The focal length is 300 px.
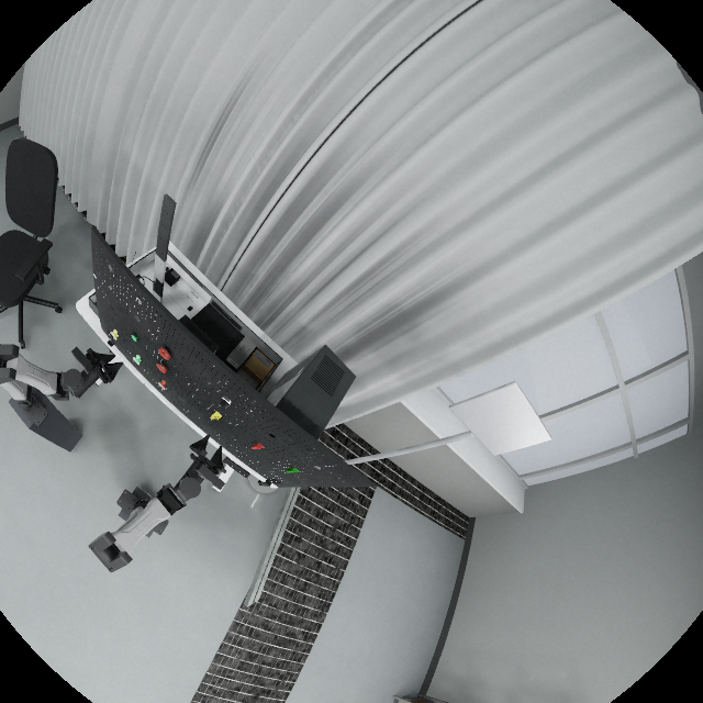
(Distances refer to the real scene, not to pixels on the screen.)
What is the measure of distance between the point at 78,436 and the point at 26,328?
861 millimetres

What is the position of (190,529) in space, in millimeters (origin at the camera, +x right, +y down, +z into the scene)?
(-1015, 1125, 1474)

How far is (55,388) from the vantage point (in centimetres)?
57.2

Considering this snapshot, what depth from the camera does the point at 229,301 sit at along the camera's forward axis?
139.5cm

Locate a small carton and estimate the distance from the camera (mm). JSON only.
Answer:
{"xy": [263, 366], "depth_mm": 1330}

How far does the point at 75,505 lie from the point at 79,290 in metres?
1.451

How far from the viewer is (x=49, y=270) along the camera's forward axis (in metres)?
1.339

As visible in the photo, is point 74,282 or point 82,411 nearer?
point 82,411

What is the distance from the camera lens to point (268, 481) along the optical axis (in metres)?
1.166

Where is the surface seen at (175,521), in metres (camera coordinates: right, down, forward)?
(-1.096, 1.055, 1.438)

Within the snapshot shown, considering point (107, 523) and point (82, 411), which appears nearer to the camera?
point (107, 523)

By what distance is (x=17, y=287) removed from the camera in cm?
86.6

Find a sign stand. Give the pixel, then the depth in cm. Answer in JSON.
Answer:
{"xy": [503, 414], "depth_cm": 77.8}

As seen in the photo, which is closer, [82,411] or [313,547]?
[82,411]

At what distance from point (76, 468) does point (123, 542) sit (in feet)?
4.256

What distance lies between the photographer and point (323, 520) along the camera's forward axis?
210.1 centimetres

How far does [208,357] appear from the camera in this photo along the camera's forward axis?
24.81 inches

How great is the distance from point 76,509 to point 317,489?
5.807ft

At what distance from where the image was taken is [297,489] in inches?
79.55
